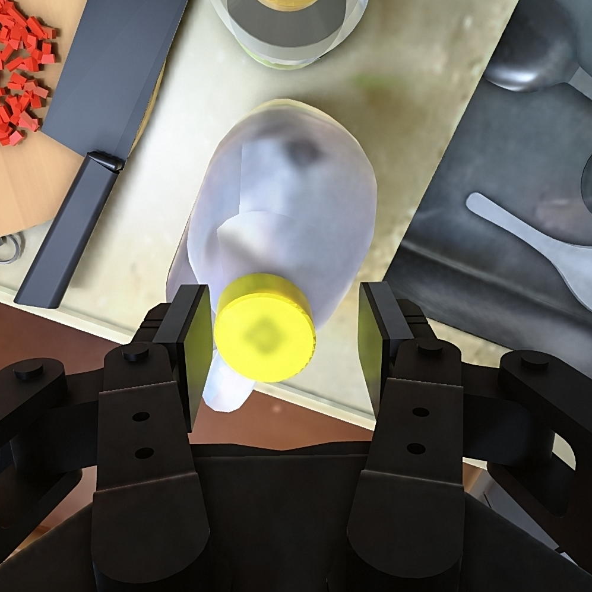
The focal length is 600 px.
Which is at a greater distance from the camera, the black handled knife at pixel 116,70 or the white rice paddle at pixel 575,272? The white rice paddle
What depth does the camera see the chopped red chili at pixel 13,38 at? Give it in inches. 14.9 in
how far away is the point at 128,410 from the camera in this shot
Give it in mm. 90 mm
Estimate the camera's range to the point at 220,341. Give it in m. 0.210 m
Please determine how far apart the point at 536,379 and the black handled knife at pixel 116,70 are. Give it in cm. 36.5 cm
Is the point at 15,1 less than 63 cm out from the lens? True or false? True
